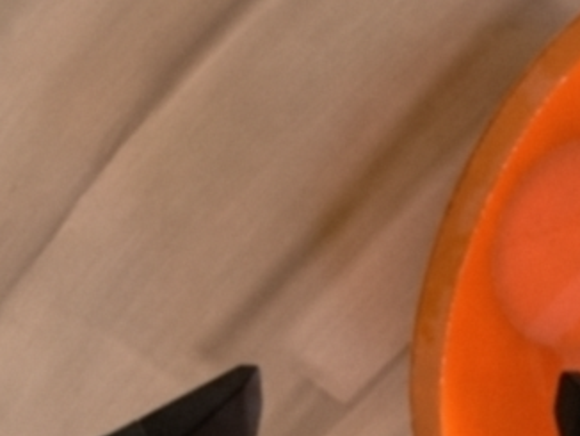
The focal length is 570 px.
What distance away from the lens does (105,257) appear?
8.19 inches

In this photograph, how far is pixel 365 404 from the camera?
232 mm

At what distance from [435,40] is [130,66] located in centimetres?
11.0

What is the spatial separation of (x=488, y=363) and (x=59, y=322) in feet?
0.562

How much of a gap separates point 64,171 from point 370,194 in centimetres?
11.4

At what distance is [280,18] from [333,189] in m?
0.066

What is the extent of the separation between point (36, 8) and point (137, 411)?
16.2 centimetres

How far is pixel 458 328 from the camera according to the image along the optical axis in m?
0.198

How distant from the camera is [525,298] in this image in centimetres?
22.3

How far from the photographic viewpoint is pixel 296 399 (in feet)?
0.749

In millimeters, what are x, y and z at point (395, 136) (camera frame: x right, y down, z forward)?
(39, -31, 208)

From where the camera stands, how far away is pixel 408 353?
0.228 m

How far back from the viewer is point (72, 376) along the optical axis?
0.217 metres

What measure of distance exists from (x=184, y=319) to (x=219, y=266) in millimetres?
26

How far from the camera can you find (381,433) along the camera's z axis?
0.774 ft

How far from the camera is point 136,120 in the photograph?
7.82 inches

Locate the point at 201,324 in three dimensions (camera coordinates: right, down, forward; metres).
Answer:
(-0.035, 0.041, 0.217)

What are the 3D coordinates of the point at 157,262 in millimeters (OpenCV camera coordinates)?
(-50, 16, 211)
